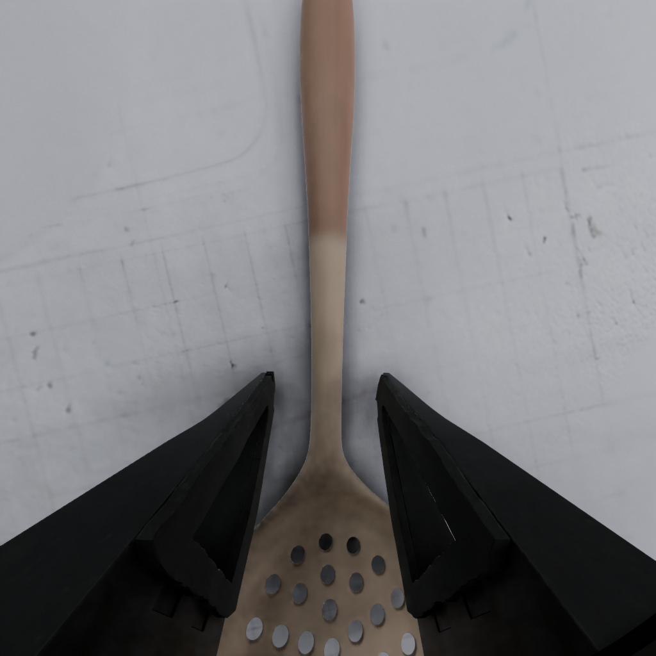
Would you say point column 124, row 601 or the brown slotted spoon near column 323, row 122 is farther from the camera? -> The brown slotted spoon near column 323, row 122
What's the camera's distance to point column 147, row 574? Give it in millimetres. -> Approximately 35 mm
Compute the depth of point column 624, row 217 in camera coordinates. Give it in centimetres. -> Approximately 11.0 cm
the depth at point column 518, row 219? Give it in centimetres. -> Approximately 10.9 cm
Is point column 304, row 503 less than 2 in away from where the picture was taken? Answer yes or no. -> No
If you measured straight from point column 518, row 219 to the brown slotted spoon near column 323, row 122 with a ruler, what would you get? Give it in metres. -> Approximately 0.101 m
